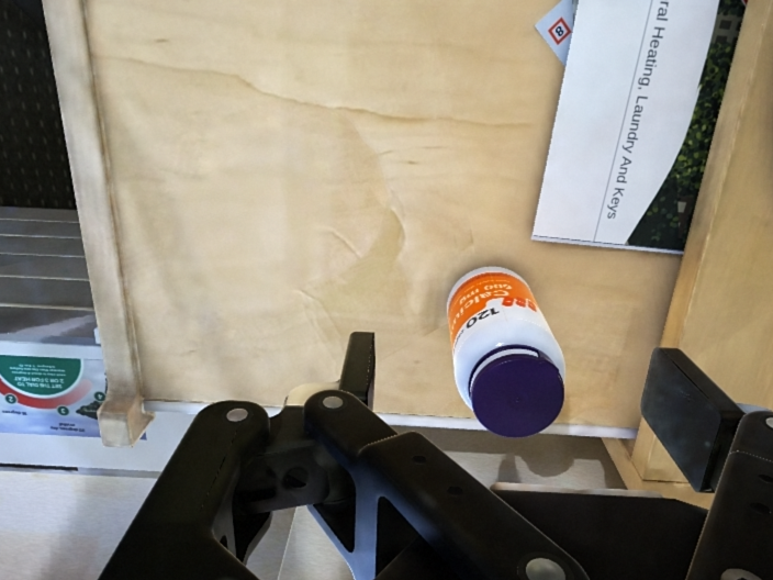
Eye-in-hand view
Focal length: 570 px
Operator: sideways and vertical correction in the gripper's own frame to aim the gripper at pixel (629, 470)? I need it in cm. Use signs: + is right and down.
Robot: (10.9, 14.7)
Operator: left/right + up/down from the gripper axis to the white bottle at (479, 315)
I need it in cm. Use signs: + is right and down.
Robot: (0.4, 2.6)
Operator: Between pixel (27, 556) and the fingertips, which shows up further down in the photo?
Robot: pixel (27, 556)
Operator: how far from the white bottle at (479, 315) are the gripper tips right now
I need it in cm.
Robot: 9.5
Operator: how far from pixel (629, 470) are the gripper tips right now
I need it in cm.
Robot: 23.0
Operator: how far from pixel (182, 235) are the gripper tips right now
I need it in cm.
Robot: 22.3
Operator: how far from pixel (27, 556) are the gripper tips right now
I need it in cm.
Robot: 42.2
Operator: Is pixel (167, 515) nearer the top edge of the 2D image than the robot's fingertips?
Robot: no
